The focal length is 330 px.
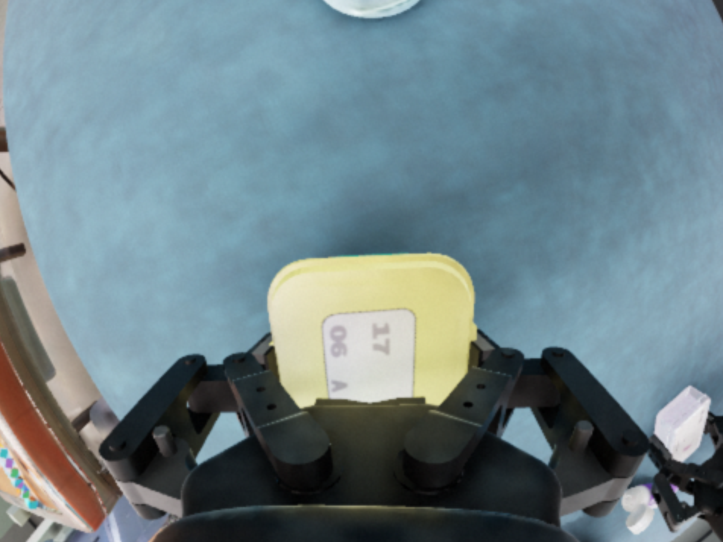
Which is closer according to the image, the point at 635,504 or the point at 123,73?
the point at 123,73

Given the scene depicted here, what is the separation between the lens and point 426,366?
115 mm

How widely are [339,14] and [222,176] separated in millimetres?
114

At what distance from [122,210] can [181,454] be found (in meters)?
0.18

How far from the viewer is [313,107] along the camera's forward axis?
0.16 m

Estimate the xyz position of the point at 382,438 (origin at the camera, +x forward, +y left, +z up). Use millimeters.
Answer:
(70, -5, -39)

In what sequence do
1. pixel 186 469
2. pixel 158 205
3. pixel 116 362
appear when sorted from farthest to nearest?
pixel 116 362 > pixel 158 205 > pixel 186 469

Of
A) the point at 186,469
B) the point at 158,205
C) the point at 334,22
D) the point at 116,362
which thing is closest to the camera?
the point at 186,469

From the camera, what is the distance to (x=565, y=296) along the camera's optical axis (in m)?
0.17

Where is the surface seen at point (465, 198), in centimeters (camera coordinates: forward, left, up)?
(16.4, -5.5, 3.9)

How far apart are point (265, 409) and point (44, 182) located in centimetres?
28.1

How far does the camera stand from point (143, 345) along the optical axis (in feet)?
0.65

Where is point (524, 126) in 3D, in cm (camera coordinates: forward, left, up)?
(15.3, -9.0, 8.1)

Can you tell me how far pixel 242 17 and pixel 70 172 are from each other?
16.9cm

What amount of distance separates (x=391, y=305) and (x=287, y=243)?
86mm

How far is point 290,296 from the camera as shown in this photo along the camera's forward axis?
0.11 meters

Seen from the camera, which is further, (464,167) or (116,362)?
(116,362)

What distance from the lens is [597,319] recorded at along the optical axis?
177mm

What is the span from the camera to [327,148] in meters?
0.16

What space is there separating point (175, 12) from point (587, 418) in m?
0.29

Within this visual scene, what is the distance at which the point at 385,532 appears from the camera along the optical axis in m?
0.02

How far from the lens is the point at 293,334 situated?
0.11 metres

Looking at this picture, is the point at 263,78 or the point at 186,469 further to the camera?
the point at 263,78
